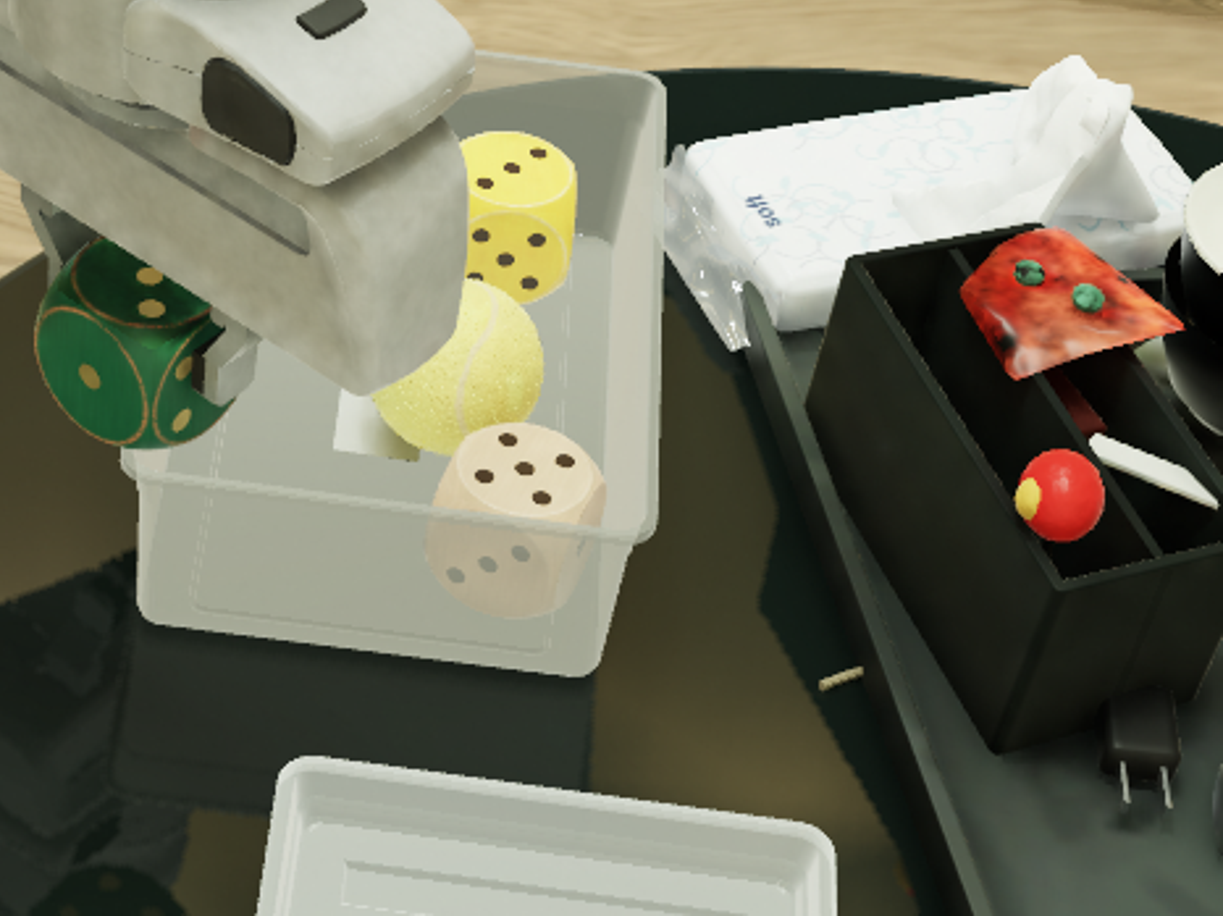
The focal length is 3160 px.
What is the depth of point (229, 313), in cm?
89.8
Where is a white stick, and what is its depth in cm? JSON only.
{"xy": [1150, 471], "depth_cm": 107.3}
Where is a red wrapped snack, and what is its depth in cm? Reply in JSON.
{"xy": [1077, 292], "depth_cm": 110.4}
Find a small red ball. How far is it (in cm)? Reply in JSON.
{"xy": [1064, 505], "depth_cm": 101.9}
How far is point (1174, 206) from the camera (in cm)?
126.4
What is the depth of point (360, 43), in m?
0.831
